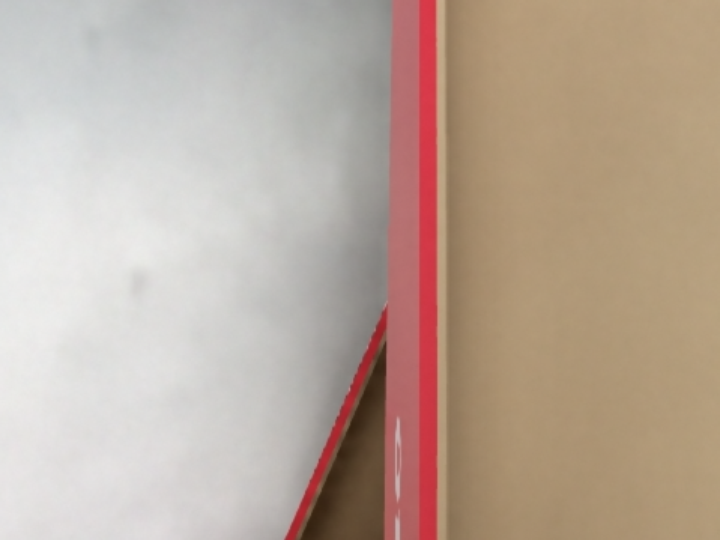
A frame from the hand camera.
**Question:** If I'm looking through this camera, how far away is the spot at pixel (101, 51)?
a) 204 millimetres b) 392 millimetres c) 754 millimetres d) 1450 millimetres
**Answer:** a) 204 millimetres

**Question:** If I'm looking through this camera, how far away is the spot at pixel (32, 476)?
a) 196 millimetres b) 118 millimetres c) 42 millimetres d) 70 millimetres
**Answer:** a) 196 millimetres

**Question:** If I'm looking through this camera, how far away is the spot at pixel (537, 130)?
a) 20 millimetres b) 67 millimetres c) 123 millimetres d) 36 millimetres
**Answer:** c) 123 millimetres

